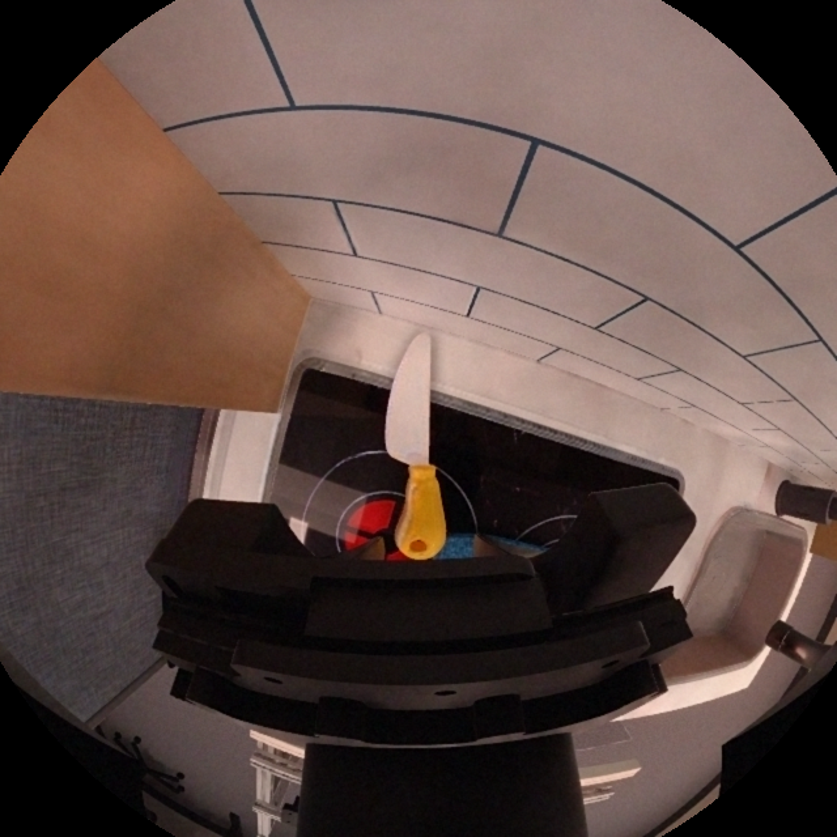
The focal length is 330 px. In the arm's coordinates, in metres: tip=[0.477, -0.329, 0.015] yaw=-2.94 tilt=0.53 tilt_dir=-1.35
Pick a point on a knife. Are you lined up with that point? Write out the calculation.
Knife: pixel (429, 527)
Going straight down, the gripper lands at: (428, 534)
Offset right in the image: about 0.001 m
Offset up in the image: about 0.003 m
Image right, in the arm's axes = (cos(yaw), sin(yaw)) = (cos(-2.94), sin(-2.94)) = (-0.980, -0.200)
Image up, in the arm's axes = (-sin(yaw), cos(yaw)) = (0.200, -0.980)
Move = offset right * image right + offset up * image up = 0.001 * (-0.980, -0.200) + 0.003 * (0.200, -0.980) = (0.000, -0.003) m
Target = tip + move = (0.477, -0.329) + (0.000, -0.003) = (0.477, -0.332) m
Distance to move = sqrt(0.000^2 + (-0.003)^2) = 0.003 m
Lined up (within 0.02 m)? 0.003 < 0.02, so yes
